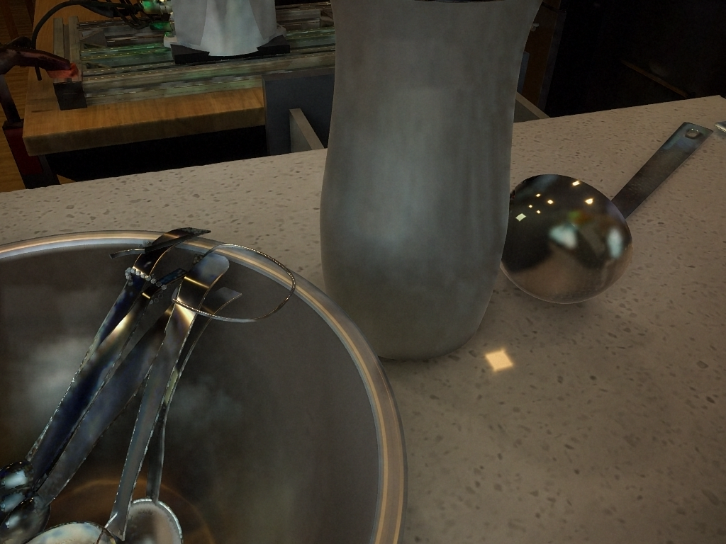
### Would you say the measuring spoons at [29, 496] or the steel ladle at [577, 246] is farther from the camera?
the steel ladle

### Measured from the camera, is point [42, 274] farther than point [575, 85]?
no

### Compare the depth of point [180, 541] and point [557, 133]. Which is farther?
point [557, 133]

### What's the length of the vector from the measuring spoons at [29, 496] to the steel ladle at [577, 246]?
236 mm

